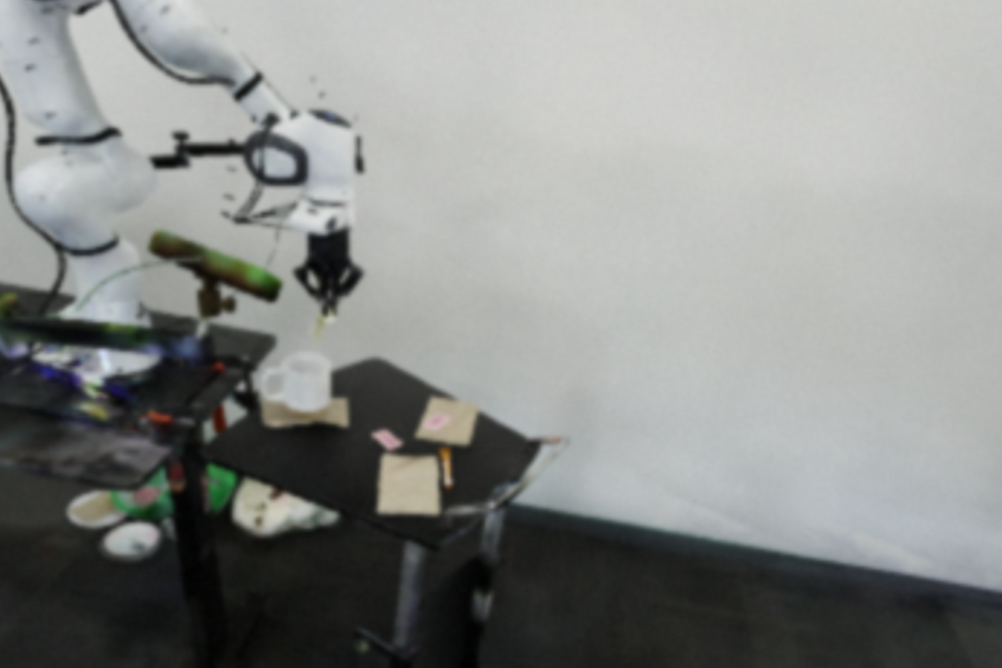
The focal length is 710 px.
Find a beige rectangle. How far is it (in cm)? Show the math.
Position in the image: (399, 489)
Edge pixels: (377, 483), (438, 483)
Size in the image = 438 − 377 = 61 px
True size ≈ 10.9 cm
Depth = focal length × true size / size in the image = 710 × 10.9 / 61 = 126.9 cm
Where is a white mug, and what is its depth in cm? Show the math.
Position in the image: (309, 396)
Edge pixels: (296, 355), (296, 420)
Size in the image = 420 − 355 = 65 px
True size ≈ 12.9 cm
Depth = focal length × true size / size in the image = 710 × 12.9 / 65 = 140.9 cm
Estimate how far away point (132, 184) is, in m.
1.250
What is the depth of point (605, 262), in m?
2.145
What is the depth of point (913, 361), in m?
2.241
